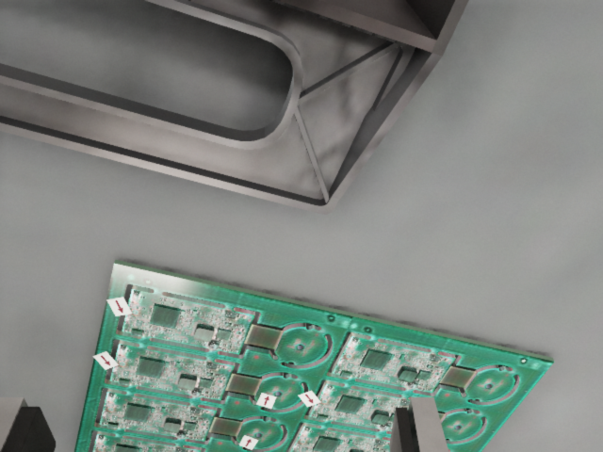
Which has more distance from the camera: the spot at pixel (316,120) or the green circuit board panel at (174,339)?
The green circuit board panel at (174,339).
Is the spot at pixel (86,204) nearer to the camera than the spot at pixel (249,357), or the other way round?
The spot at pixel (86,204).
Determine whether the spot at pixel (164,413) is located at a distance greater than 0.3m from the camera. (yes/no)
No.
